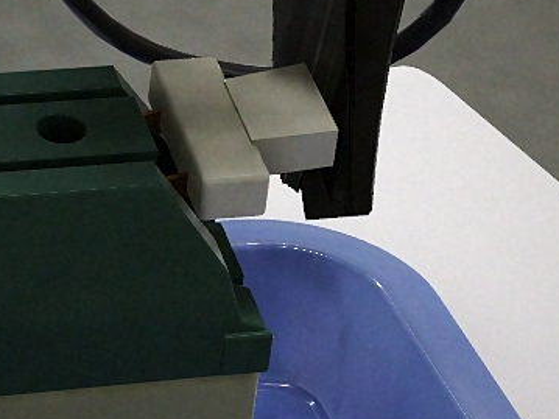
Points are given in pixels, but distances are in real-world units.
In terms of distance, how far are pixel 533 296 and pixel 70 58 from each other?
65.68 inches

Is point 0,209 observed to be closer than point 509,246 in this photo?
Yes

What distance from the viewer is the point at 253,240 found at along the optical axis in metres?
0.713

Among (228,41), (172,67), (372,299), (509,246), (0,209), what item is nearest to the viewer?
(0,209)

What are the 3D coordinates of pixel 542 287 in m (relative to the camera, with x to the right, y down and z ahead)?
(0.063, 0.019, 0.777)

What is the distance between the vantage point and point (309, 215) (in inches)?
20.10

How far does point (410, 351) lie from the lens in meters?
0.688

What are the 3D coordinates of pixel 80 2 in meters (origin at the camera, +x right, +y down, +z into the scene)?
(-0.039, -0.040, 0.635)

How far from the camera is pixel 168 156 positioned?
1.656 ft

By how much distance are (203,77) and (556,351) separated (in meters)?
0.272

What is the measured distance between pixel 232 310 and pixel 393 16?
5.0cm

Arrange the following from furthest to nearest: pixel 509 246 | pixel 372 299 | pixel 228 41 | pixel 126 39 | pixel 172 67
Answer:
pixel 228 41
pixel 509 246
pixel 372 299
pixel 126 39
pixel 172 67

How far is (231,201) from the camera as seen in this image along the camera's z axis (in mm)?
480

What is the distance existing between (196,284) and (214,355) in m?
0.014

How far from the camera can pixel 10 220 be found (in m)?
0.471

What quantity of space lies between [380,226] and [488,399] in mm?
125

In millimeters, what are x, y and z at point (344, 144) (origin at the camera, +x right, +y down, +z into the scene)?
(10, -10, 492)

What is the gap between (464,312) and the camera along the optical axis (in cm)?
76.3

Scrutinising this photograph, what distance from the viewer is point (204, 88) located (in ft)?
1.627

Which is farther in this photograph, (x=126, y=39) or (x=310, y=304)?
(x=310, y=304)

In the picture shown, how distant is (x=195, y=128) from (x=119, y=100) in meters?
0.013

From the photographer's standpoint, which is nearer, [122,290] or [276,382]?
[122,290]

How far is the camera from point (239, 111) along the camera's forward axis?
1.609 ft
